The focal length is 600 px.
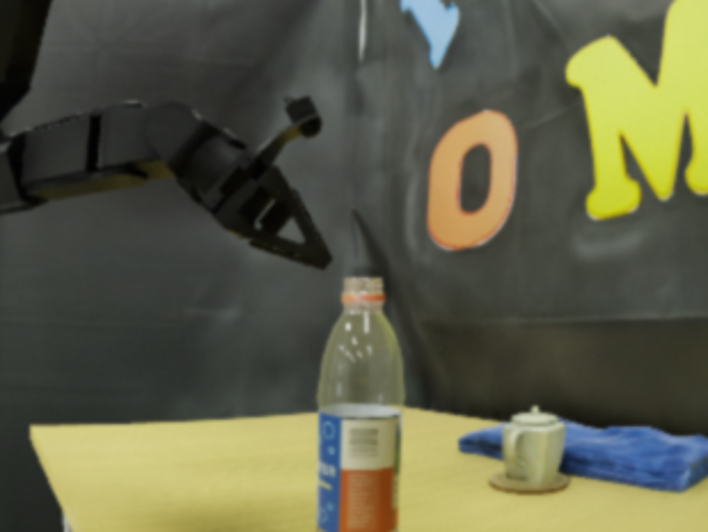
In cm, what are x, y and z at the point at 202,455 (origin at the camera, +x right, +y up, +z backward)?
(-20.5, -26.6, -78.8)

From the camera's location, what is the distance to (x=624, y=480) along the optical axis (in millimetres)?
606

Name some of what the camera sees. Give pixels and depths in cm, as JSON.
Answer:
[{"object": "clear water bottle", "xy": [372, 407], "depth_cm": 40.1}, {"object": "blue towel", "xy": [656, 471], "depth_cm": 58.3}]

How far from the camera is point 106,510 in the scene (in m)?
0.51

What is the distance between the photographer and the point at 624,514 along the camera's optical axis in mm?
507

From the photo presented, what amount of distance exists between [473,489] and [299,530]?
0.23 meters

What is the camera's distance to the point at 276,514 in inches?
21.36

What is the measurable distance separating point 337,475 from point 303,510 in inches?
7.44

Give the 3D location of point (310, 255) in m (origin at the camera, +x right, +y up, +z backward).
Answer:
(-0.035, 0.008, -0.485)

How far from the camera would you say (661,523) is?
0.47 m

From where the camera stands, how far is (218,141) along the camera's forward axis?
52.2 centimetres

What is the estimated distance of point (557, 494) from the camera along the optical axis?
23.50 inches

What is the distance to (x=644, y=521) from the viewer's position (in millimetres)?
481
